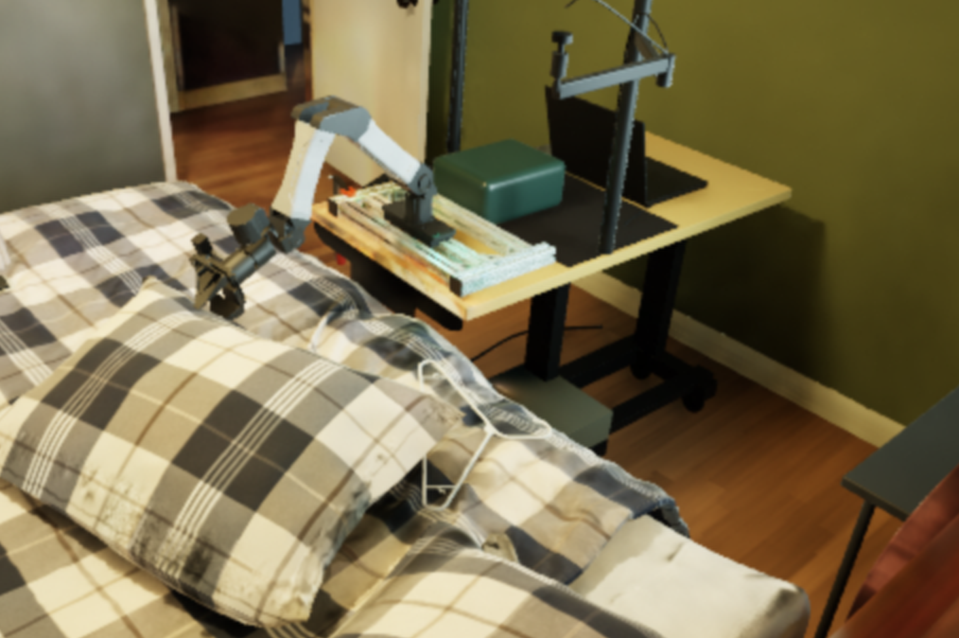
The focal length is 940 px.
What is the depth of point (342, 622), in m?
1.31
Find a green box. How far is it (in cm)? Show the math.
Location: (465, 176)
Opposite edges: (442, 197), (564, 165)
Size in the image = √((564 - 442)² + (197 - 165)²) = 126 px
Physical size ≈ 30.7 cm
Distance from the camera = focal length × physical size / size in the image = 940 × 30.7 / 126 = 229.0 cm
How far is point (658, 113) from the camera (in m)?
3.00
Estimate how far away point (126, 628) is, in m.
1.29
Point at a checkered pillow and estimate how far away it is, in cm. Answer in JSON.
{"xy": [255, 494], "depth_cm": 133.6}
